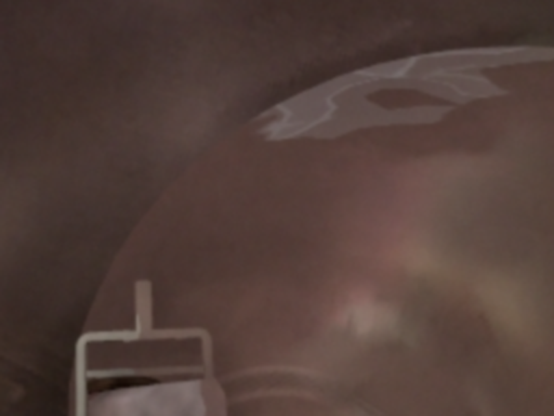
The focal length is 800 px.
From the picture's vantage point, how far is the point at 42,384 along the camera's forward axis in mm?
194

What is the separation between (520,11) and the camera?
6.59 inches

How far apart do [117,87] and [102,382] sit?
0.225 feet

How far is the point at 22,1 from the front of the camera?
15.4cm

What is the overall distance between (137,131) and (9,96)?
0.102 ft

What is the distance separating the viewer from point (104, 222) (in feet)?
0.63

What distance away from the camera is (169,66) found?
0.18m

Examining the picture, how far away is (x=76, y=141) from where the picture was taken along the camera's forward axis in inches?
7.11

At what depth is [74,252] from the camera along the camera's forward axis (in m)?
0.19

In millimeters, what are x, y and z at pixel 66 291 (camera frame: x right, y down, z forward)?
(-52, 20, 194)

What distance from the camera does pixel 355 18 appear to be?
174 mm

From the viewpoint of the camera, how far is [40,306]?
19.2cm

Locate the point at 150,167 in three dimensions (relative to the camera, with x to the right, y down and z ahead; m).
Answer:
(-0.031, -0.010, 0.191)

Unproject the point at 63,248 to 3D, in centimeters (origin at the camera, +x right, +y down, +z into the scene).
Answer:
(-5.1, 1.0, 19.1)
